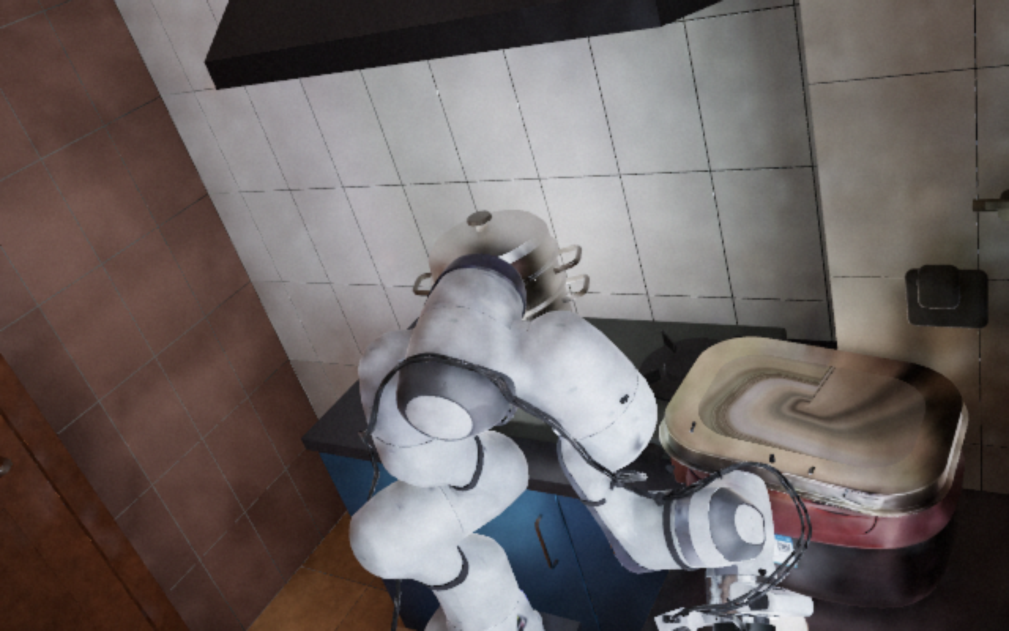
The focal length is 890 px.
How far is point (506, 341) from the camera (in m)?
0.890
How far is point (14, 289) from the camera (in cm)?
206.0
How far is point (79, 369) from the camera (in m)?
2.203
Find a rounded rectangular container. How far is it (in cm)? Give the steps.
Location: (820, 403)
Edges: (679, 385), (959, 455)
Size in the image = √((959 − 679)² + (455 − 385)²) = 289 px
Actual size ≈ 38.0 cm
Distance = focal length × actual size / size in the image = 890 × 38.0 / 289 = 117.0 cm
